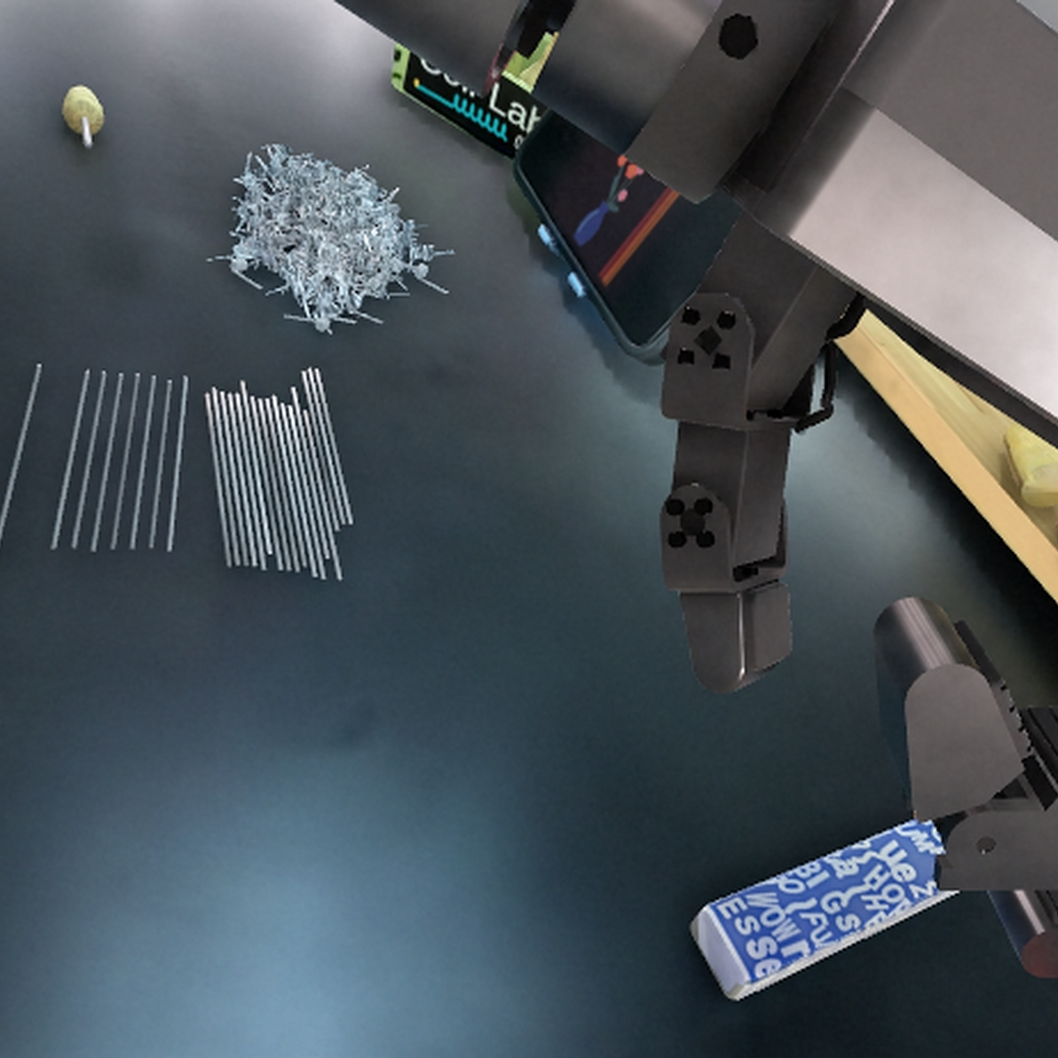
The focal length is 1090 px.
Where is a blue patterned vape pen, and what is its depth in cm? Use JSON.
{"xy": [740, 942], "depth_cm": 26.2}
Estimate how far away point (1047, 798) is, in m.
0.168
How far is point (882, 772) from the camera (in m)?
0.337
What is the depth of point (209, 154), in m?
0.436
